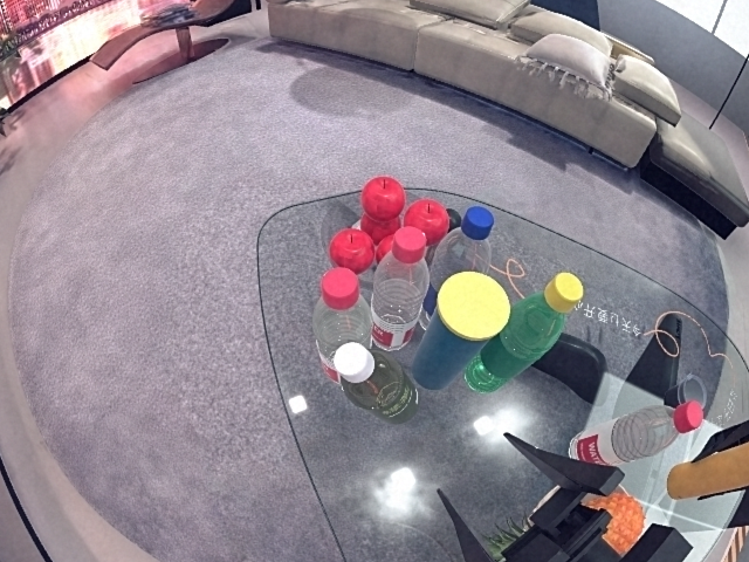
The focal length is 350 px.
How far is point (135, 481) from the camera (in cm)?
55.9
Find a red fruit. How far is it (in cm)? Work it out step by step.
Position in the image: (356, 259)
Opposite edges: (332, 239), (373, 259)
Size in the image = sqrt((373 - 332)^2 + (259 - 239)^2) = 46 px
True size: about 6.5 cm
Distance = focal length * true size / size in the image = 350 * 6.5 / 46 = 49.5 cm
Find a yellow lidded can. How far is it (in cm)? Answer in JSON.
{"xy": [434, 354], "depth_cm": 35.6}
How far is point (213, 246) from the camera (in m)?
1.027
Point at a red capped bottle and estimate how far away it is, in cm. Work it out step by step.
Position in the image: (392, 323)
Opposite edges: (372, 297), (422, 306)
Size in the image = sqrt((422 - 372)^2 + (306 - 297)^2) = 51 px
True size: about 5.8 cm
Distance = focal length * true size / size in the image = 350 * 5.8 / 51 = 39.8 cm
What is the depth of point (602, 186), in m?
1.371
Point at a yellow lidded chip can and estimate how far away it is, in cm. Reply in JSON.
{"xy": [688, 473], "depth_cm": 29.3}
